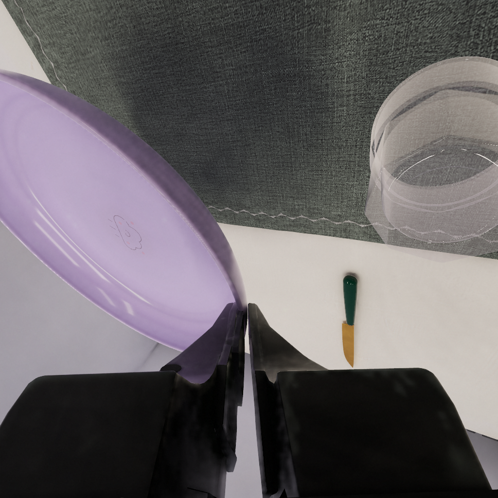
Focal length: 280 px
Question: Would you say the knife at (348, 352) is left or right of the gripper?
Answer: Right.

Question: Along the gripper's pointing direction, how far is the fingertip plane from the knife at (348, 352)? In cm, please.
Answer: 8.8 centimeters.

